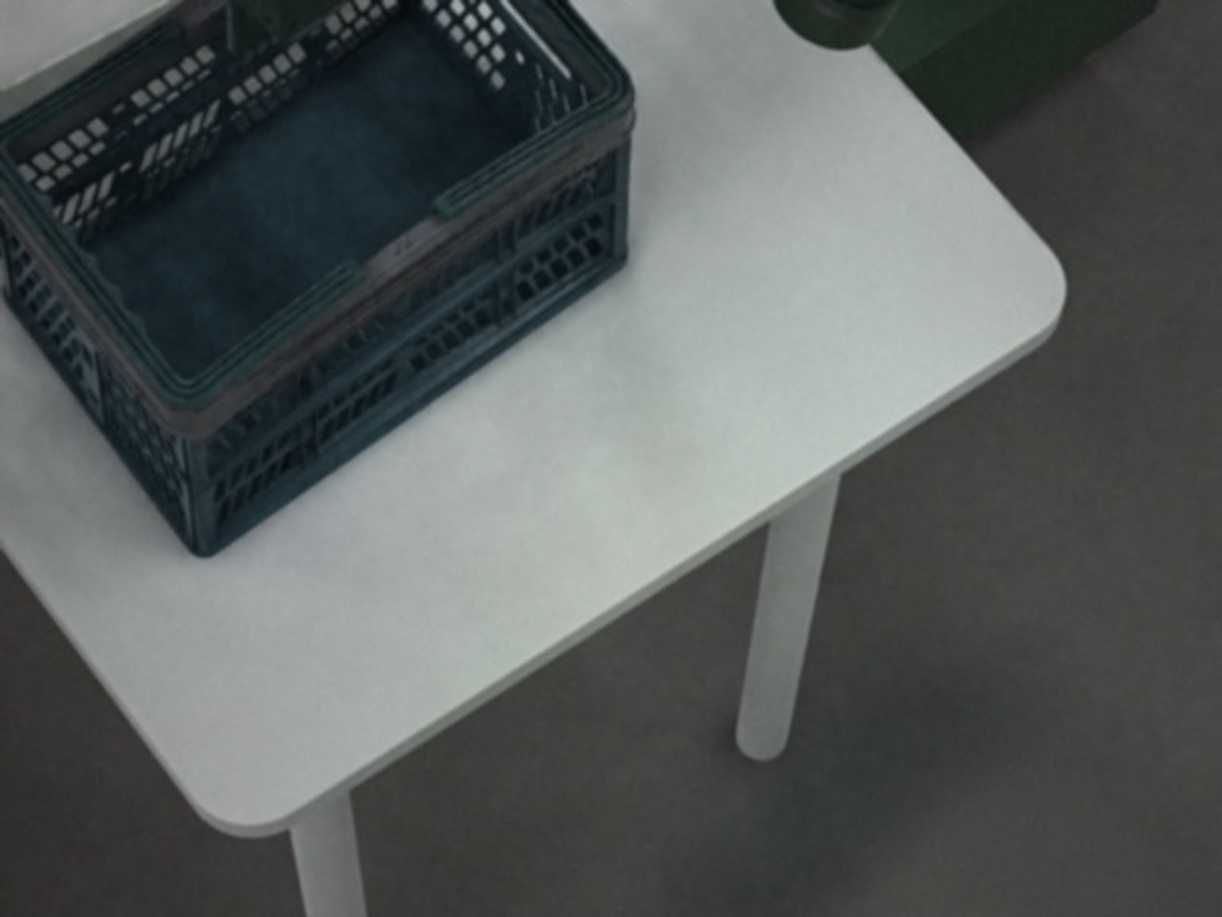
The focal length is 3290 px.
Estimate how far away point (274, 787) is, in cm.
172.2
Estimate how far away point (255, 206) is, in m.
1.866
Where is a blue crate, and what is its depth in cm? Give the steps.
Position in the image: (190, 355)
Opposite edges: (57, 374), (575, 10)
Size in the image = sqrt((575 - 57)^2 + (374 - 10)^2) = 633 px
Real size ≈ 35.0 cm
Depth = focal length * real size / size in the image = 3290 * 35.0 / 633 = 181.9 cm
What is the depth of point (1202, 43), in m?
2.894
